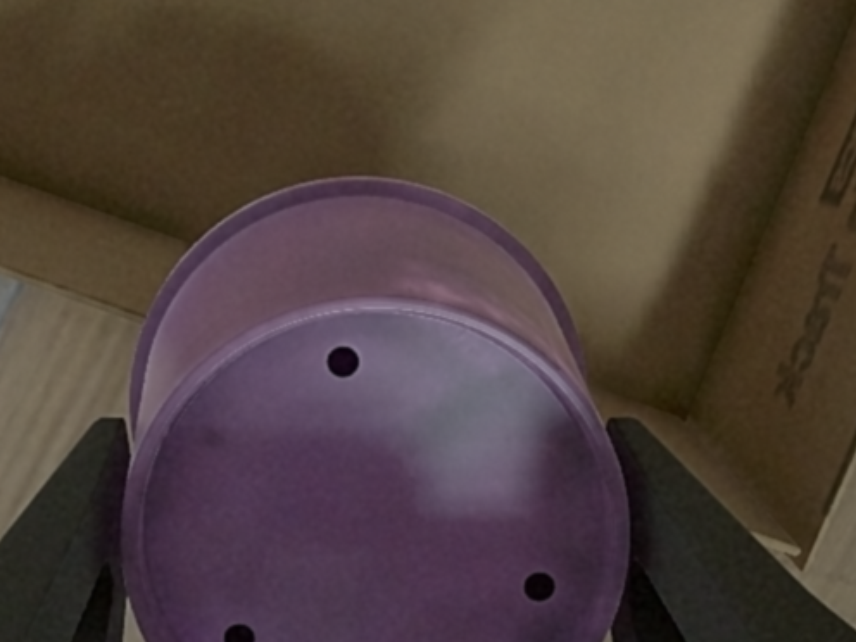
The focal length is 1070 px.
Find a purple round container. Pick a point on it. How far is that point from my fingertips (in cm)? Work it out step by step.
Where the fingertips would meet: at (365, 453), depth ~ 12.3 cm
Purple round container: at (337, 409), depth ~ 10.4 cm
Forward = object depth - fingertip depth = 10.4 - 12.3 = -1.9 cm
Right of the fingertips ~ -0.4 cm
Down from the fingertips ~ -0.9 cm
Straight-line distance = sqrt(forward**2 + right**2 + down**2) = sqrt((-1.9)**2 + (-0.4)**2 + (-0.9)**2) = 2.1 cm
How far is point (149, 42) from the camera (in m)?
0.222
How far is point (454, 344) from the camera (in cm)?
10.3
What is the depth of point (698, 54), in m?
0.224
